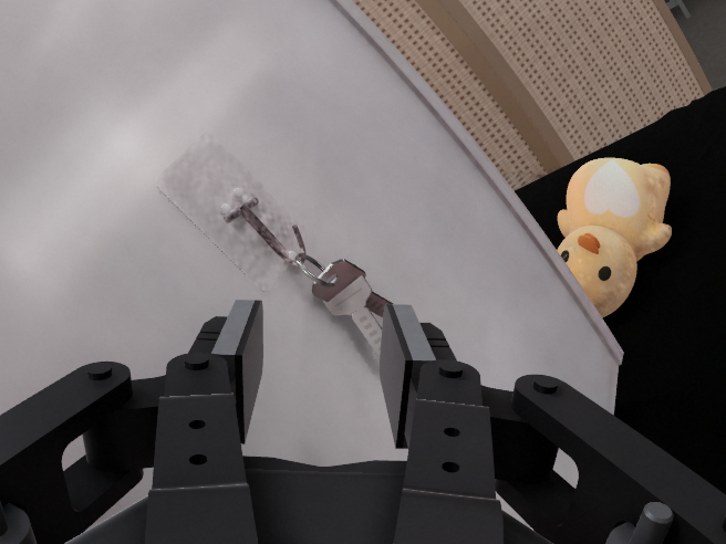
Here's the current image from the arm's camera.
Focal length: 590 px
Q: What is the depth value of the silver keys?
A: Roughly 23.8 centimeters.
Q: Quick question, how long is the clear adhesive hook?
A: Roughly 6.1 centimeters.
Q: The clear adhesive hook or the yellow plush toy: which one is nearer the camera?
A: The clear adhesive hook.
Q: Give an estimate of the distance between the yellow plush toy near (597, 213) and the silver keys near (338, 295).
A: Roughly 44.5 centimeters.
